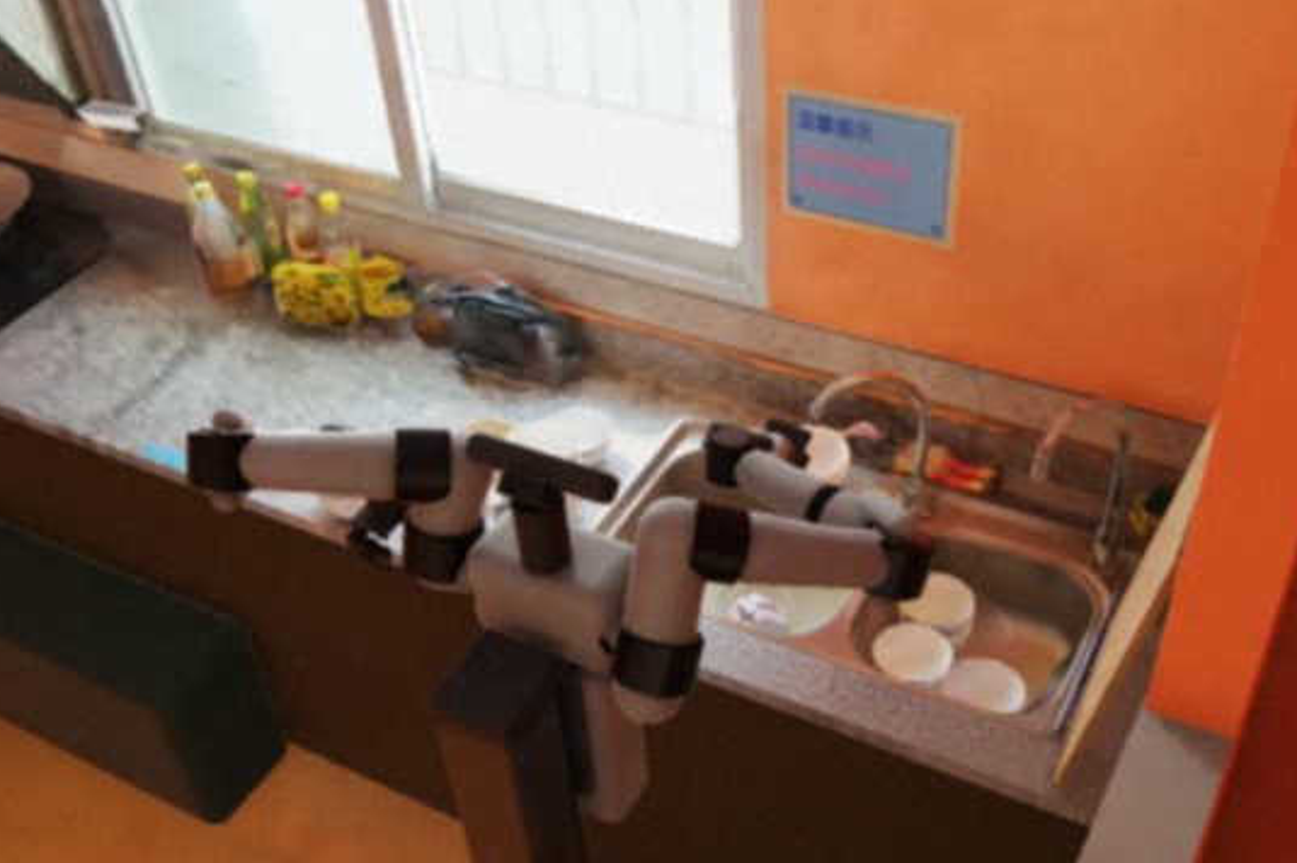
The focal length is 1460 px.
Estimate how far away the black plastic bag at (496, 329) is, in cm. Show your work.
Real span: about 41.5 cm
Edge pixels: (388, 286), (586, 365)
Span in pixels = sqrt((586 - 388)^2 + (365 - 286)^2) = 213 px
Depth = focal length * real span / span in pixels = 1460 * 41.5 / 213 = 284.5 cm
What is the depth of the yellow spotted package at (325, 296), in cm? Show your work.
Real span: about 16.7 cm
Edge pixels: (274, 288), (355, 301)
Span in pixels = sqrt((355 - 274)^2 + (301 - 288)^2) = 82 px
Depth = focal length * real span / span in pixels = 1460 * 16.7 / 82 = 297.3 cm
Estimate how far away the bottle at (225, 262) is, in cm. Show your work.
Real span: about 28.2 cm
Edge pixels: (201, 181), (242, 318)
Span in pixels = sqrt((242 - 201)^2 + (318 - 181)^2) = 143 px
Depth = focal length * real span / span in pixels = 1460 * 28.2 / 143 = 287.9 cm
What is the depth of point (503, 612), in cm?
168.9
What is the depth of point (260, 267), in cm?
292.5
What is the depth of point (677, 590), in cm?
156.1
